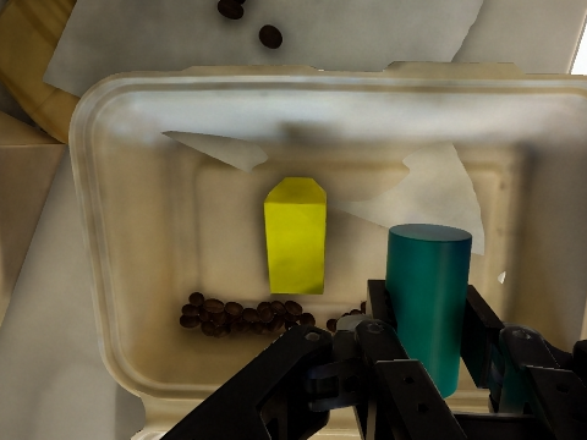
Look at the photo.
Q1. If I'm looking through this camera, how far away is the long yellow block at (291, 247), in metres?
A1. 0.208

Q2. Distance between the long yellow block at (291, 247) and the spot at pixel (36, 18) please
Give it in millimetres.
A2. 170

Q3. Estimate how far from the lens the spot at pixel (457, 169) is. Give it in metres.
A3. 0.205

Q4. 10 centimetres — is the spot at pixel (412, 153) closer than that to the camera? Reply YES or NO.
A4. NO

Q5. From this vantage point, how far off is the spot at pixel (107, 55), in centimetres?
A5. 20.6

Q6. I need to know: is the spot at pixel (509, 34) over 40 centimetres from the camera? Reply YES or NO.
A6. NO

